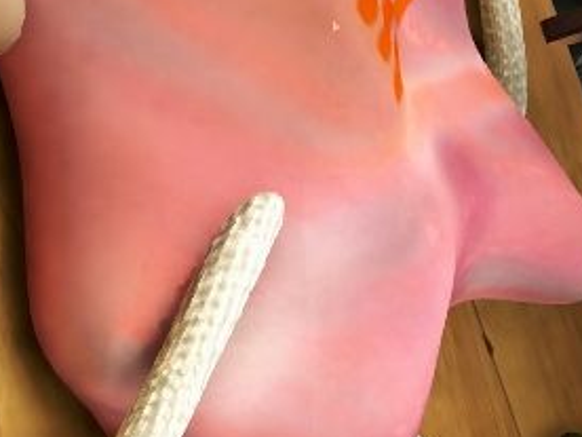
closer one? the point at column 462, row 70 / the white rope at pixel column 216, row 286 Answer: the white rope at pixel column 216, row 286
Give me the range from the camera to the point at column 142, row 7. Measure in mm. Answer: 878 millimetres
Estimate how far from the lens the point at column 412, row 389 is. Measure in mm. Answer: 915 millimetres
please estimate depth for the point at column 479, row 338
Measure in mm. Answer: 1102 millimetres
